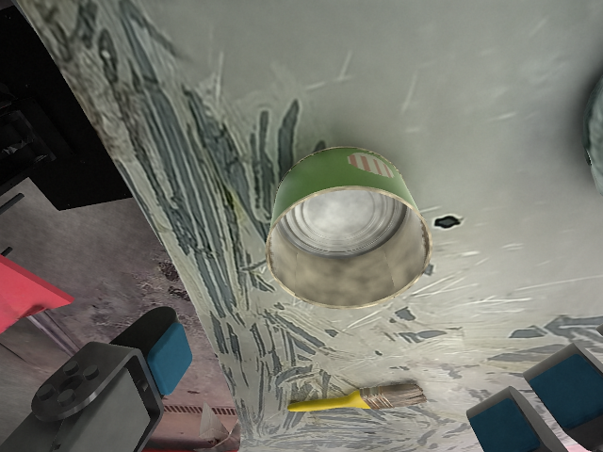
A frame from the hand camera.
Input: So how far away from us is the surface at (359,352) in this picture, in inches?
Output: 14.0
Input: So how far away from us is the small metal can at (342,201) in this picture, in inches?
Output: 8.8
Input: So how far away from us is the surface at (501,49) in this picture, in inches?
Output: 6.6
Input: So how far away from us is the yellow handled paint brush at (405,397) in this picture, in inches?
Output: 15.7
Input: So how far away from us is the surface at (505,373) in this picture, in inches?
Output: 14.6
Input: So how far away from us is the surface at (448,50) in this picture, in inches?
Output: 6.6
